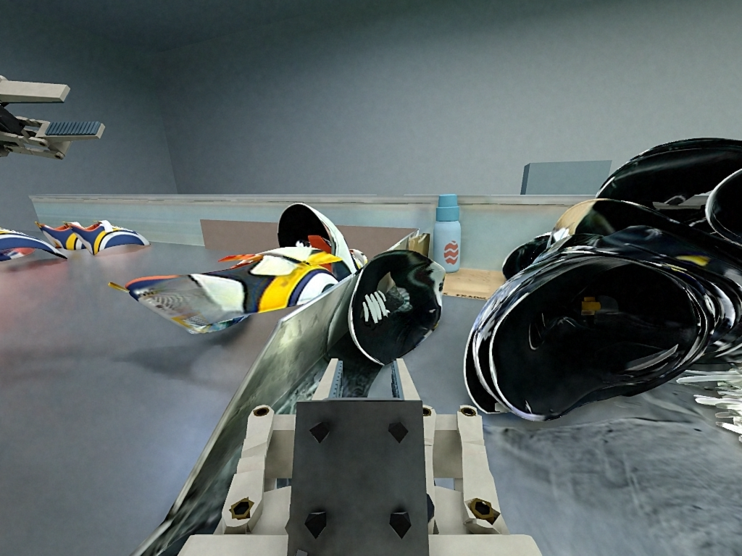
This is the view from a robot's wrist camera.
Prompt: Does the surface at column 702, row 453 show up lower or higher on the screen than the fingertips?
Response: lower

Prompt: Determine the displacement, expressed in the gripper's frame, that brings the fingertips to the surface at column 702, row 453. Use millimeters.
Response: right 283 mm, down 96 mm and forward 47 mm

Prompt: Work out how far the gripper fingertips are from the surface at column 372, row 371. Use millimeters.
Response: 179 mm

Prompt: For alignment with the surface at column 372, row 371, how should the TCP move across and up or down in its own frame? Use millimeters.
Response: right 5 mm and down 80 mm

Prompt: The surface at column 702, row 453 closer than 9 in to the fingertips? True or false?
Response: false

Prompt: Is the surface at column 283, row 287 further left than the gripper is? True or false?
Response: true

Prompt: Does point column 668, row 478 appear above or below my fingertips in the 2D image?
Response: below

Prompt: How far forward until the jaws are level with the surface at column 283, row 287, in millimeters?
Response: 120 mm

